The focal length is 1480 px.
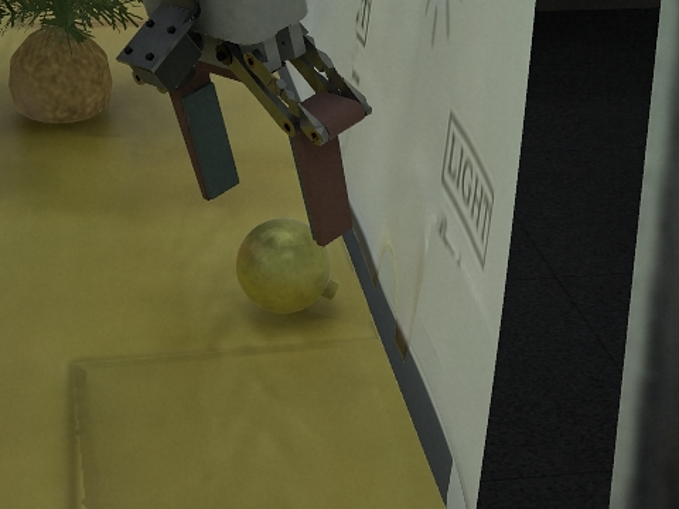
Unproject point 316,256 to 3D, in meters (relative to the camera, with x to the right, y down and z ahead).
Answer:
(-0.012, 0.001, 0.745)

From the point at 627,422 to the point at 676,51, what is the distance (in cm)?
12.5

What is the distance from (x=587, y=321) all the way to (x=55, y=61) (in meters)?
1.53

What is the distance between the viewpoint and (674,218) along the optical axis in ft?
1.46

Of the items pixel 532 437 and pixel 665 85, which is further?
pixel 532 437

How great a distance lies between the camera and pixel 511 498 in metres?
1.93

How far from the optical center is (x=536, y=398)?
2170mm

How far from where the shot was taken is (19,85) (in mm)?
1020

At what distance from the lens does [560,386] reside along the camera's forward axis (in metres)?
2.20

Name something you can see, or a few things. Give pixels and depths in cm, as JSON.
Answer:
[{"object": "small green tree", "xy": [60, 82], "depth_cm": 101.0}, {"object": "gold ornament ball", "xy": [296, 280], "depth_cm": 73.9}]

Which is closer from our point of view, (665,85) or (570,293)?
(665,85)

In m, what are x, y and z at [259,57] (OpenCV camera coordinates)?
(-0.035, -0.088, 0.659)

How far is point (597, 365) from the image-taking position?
89.06 inches

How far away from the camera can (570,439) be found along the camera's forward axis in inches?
81.37

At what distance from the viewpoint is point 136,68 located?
2.186 feet

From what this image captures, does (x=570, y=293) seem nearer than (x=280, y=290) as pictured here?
No

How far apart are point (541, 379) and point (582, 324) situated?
20.3cm

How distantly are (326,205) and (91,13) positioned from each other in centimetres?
36.1
